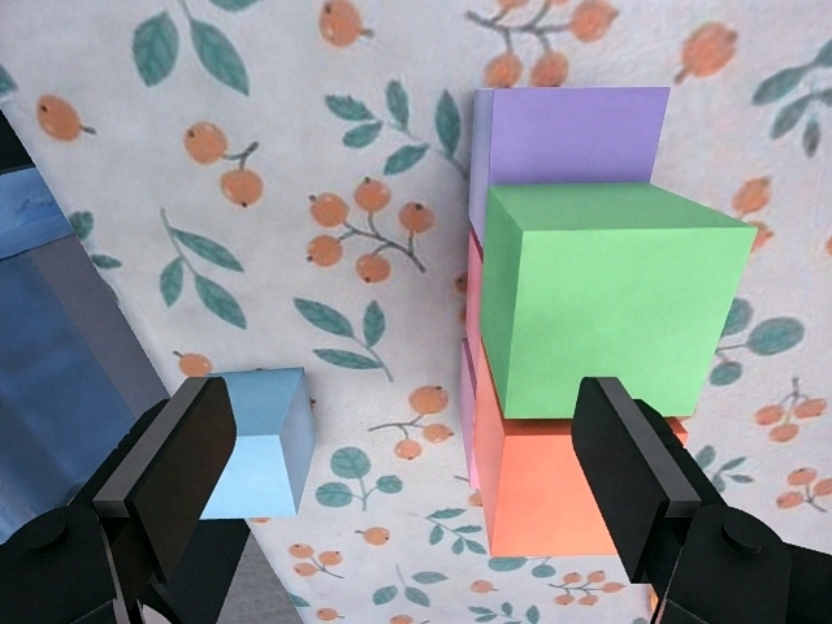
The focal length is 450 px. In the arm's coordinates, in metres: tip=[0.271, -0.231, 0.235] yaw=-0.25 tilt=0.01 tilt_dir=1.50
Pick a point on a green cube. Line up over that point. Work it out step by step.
Green cube: pixel (573, 294)
Where the gripper would land: (411, 214)
Error right in the picture ≈ 0.054 m
Error up in the picture ≈ 0.012 m (measured in the arm's xy plane; from this camera angle, the point appears below the landing spot)
Picture right, in the arm's axes = (cos(yaw), sin(yaw)) = (cos(-0.25), sin(-0.25)) = (0.969, -0.247)
Picture up, in the arm's axes = (-sin(yaw), cos(yaw)) = (0.247, 0.969)
Move = error right · picture right + error up · picture up = 0.054 · (0.969, -0.247) + 0.012 · (0.247, 0.969) = (0.055, -0.002) m
New position = tip + move = (0.271, -0.231) + (0.055, -0.002) = (0.326, -0.233) m
Length of the move = √(0.055² + (-0.002)²) = 0.055 m
Lined up already (within 0.02 m)? 0.055 ≥ 0.02, so no
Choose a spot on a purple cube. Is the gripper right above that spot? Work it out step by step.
Purple cube: pixel (627, 130)
Where the gripper would land: (411, 214)
Error right in the picture ≈ 0.091 m
Error up in the picture ≈ 0.053 m
Picture right, in the arm's axes = (cos(yaw), sin(yaw)) = (cos(-0.25), sin(-0.25)) = (0.969, -0.247)
Picture up, in the arm's axes = (-sin(yaw), cos(yaw)) = (0.247, 0.969)
Move = error right · picture right + error up · picture up = 0.091 · (0.969, -0.247) + 0.053 · (0.247, 0.969) = (0.101, 0.029) m
New position = tip + move = (0.271, -0.231) + (0.101, 0.029) = (0.372, -0.202) m
Length of the move = √(0.101² + 0.029²) = 0.105 m
Lined up (within 0.02 m)? 0.105 ≥ 0.02, so no
